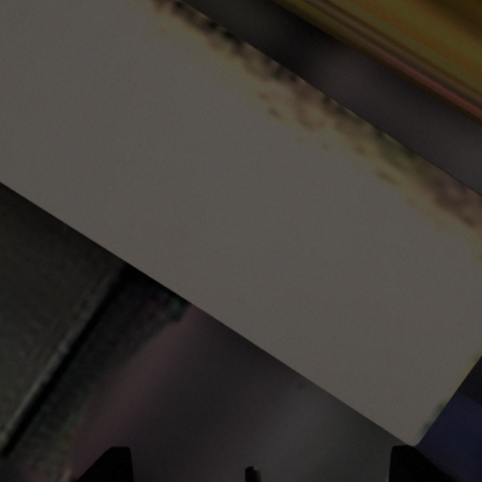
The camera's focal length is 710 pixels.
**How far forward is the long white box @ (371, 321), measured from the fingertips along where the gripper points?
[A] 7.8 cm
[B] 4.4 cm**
B

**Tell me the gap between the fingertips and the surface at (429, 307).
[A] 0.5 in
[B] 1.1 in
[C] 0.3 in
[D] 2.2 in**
D

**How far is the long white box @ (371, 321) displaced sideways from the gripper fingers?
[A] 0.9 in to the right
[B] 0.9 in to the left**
A

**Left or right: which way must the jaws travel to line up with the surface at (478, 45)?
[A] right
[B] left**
A

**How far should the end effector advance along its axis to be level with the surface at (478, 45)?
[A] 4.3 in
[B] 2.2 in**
B

